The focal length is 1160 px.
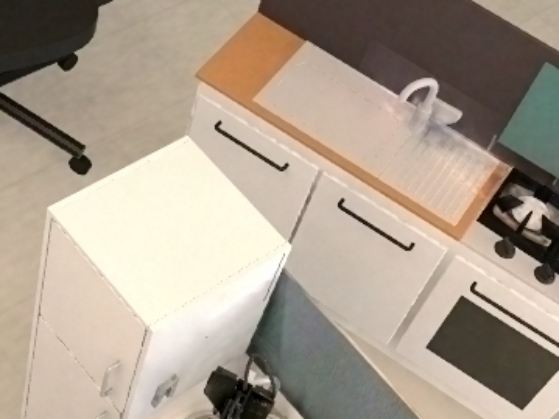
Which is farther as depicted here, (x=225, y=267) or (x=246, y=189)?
(x=246, y=189)

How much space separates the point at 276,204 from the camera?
2804 mm

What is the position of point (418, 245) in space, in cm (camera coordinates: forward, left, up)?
(263.4, -31.3, -8.1)

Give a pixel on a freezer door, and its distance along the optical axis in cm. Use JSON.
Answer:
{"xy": [66, 296], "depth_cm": 203.8}

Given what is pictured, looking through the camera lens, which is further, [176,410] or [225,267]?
[176,410]

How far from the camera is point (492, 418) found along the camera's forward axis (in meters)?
2.908

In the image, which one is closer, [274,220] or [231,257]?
[231,257]

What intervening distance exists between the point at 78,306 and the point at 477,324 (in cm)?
106.6

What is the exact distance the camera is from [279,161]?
269.9 cm

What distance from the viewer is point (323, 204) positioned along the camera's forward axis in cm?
271.6

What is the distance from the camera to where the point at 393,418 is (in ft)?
6.570

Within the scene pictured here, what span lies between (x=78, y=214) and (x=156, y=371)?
30.6 centimetres

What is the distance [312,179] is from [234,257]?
75.3 centimetres

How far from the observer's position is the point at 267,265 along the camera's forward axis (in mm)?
1984

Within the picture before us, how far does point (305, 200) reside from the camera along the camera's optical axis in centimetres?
275.5

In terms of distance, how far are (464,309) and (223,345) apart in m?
0.757

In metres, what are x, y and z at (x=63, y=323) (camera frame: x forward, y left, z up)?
(2.104, 0.398, -0.209)

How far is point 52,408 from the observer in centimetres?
235.8
